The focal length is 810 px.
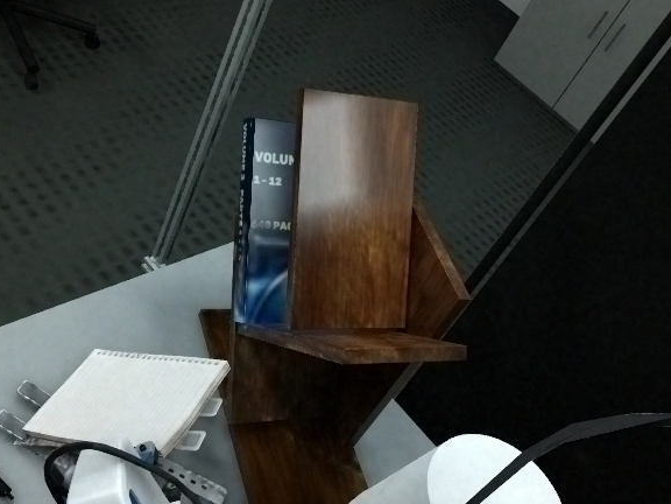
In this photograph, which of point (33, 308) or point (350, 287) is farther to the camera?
point (33, 308)

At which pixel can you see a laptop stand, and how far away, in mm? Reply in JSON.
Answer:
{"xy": [14, 424], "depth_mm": 855}

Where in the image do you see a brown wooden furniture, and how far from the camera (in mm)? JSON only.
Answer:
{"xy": [350, 222], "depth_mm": 853}

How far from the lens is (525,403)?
1165 millimetres

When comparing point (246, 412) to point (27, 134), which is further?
point (27, 134)

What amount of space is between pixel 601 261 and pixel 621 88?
21.8 cm

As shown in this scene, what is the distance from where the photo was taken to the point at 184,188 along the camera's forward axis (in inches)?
49.28

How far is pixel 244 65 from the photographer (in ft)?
3.649

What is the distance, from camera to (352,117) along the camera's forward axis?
84.8cm

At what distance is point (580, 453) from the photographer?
3.702ft

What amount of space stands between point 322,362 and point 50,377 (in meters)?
0.323

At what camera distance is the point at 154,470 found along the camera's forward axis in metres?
0.647

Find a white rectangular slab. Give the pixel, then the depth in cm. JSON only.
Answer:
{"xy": [175, 403], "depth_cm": 82.1}

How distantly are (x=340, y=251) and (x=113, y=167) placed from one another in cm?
180.8

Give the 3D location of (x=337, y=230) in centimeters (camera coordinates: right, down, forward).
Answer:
(0.2, -2.3, 84.6)

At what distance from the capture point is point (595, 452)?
3.649ft

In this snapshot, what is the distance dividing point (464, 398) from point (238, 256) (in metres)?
0.491

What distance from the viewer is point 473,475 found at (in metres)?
0.698

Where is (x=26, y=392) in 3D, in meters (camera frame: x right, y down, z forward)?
(-0.341, 0.155, 0.884)

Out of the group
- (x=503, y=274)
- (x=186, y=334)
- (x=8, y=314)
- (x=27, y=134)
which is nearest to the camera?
(x=186, y=334)
